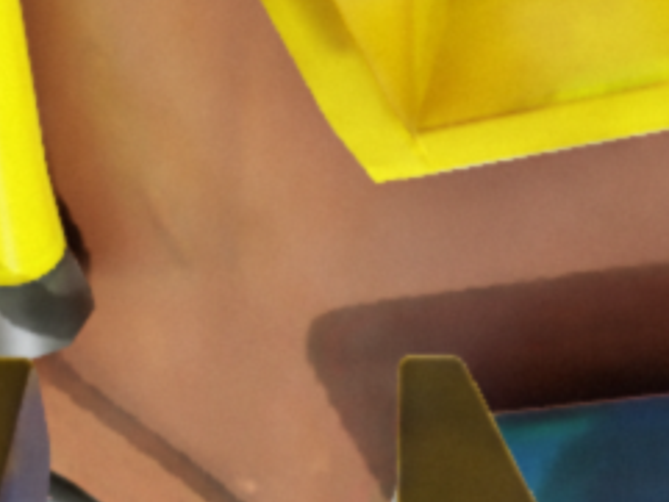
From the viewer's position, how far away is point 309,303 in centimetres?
19.5

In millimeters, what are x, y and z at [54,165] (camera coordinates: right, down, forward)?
(-25, -8, 191)

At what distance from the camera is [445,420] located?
0.433 feet

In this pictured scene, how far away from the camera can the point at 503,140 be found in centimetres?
15.1

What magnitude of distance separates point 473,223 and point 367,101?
0.121 feet

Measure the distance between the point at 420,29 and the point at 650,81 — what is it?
0.064 feet

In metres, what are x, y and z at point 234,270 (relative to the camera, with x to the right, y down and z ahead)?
(-0.009, 0.002, 0.195)

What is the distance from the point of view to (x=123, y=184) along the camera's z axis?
190 mm

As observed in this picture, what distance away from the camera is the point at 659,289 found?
0.18 metres

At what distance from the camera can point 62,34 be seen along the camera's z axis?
0.589 feet

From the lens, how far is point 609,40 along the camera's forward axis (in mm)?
150

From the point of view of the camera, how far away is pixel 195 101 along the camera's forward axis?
181 mm

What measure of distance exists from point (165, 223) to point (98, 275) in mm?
11

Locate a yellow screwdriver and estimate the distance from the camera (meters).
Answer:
(29, 298), 0.188 meters
